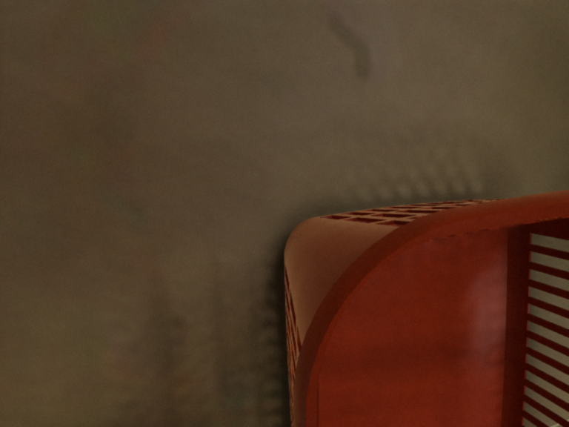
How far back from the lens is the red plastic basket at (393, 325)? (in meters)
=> About 0.205 m.
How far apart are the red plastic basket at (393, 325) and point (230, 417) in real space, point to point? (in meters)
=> Looks like 0.091 m.
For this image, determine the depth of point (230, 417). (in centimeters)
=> Approximately 20.1 cm.
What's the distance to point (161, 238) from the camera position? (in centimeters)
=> Roughly 18.0 cm from the viewpoint.
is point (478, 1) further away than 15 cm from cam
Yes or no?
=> Yes.
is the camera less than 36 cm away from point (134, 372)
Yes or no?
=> Yes.
